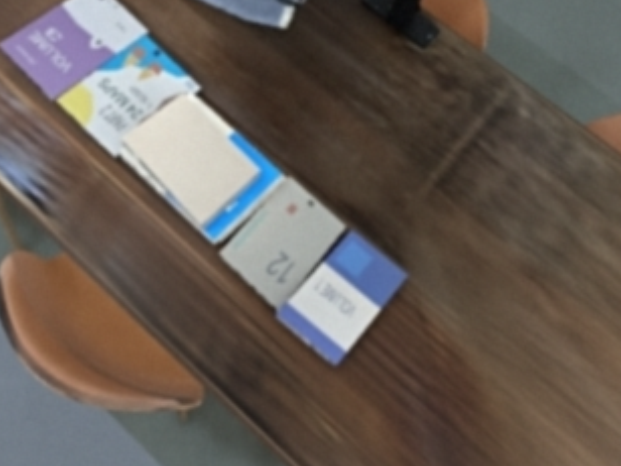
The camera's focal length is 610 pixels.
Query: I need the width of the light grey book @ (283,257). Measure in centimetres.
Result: ~21.5 cm
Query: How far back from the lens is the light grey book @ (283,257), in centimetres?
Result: ~117.2 cm
